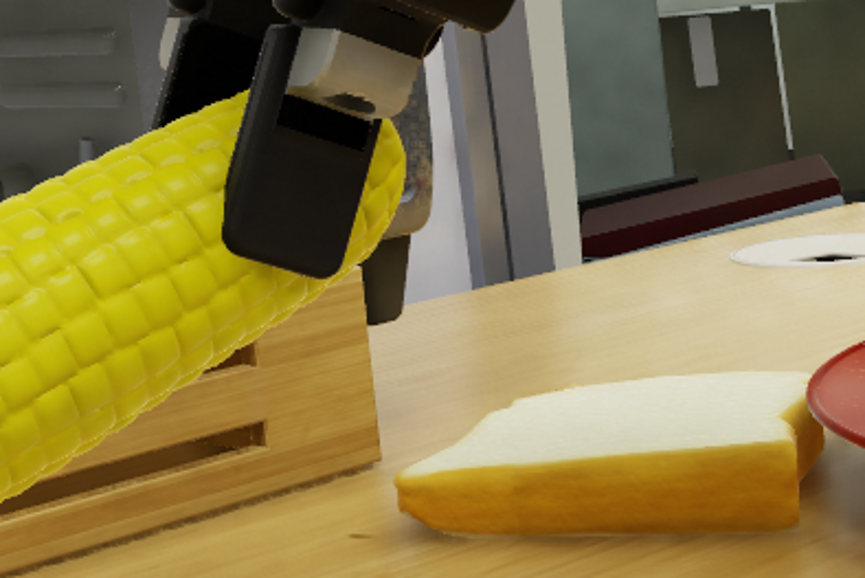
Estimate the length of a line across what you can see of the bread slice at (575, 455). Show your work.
Actual size ≈ 11.4 cm
Edges: (428, 458), (820, 451)
Size in pixels = √((820 − 428)² + (458 − 451)²) = 392 px
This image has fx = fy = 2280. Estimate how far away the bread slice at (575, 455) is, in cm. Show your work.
Distance = focal length × actual size / size in pixels = 2280 × 11.4 / 392 = 66.3 cm
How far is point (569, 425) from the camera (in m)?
0.669
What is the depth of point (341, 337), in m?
0.698
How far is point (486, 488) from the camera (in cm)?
61.7
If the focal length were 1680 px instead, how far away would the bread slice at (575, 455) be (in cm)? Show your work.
Distance = focal length × actual size / size in pixels = 1680 × 11.4 / 392 = 48.9 cm
